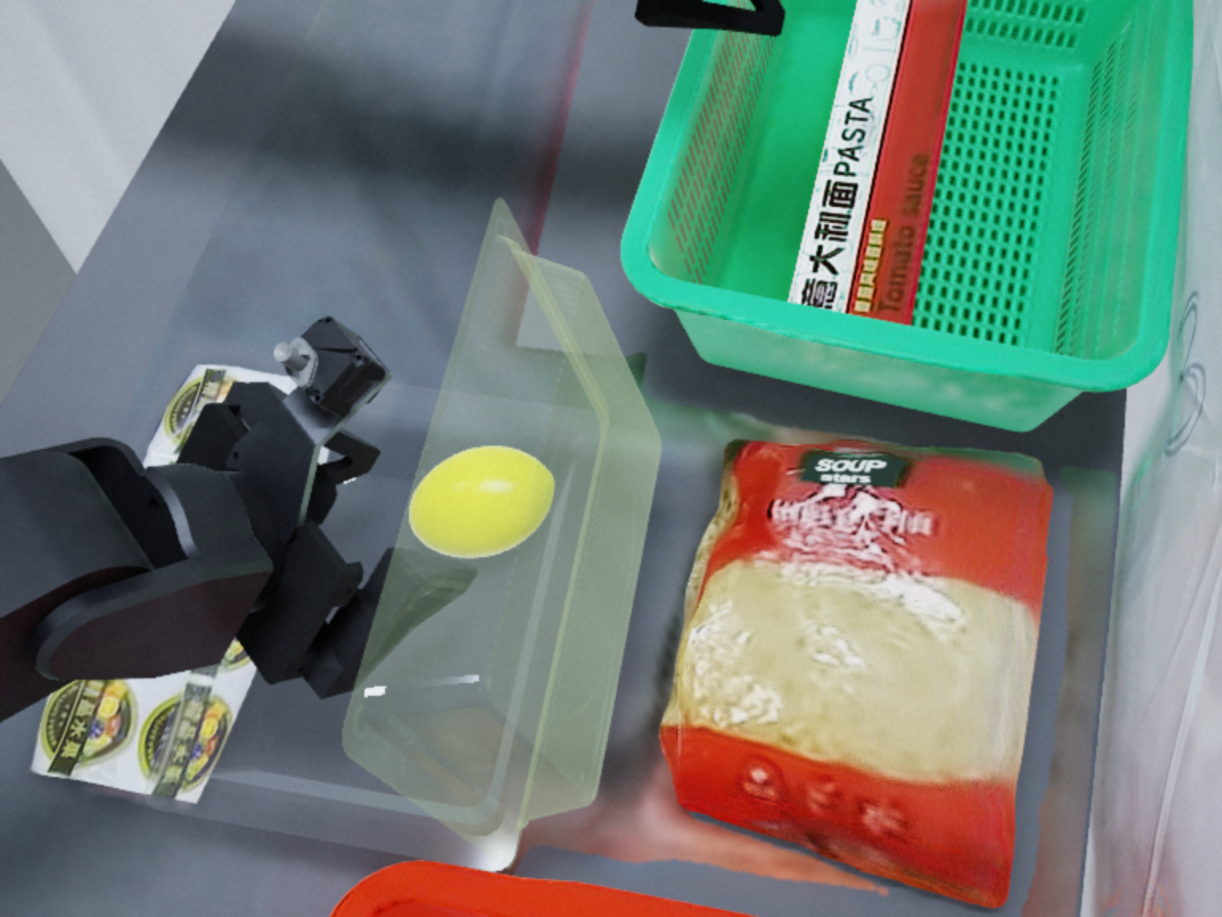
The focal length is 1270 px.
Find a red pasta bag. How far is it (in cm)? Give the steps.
Location: (796, 707)
Edge pixels: (829, 857), (877, 442)
Span in pixels = √((877 − 829)² + (857 − 442)²) = 418 px
True span ≈ 20.7 cm
Distance from the camera = focal length × true span ÷ span in pixels = 1270 × 20.7 ÷ 418 = 62.9 cm
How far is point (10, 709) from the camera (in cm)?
43.7
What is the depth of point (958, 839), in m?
0.559
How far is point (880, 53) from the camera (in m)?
0.730
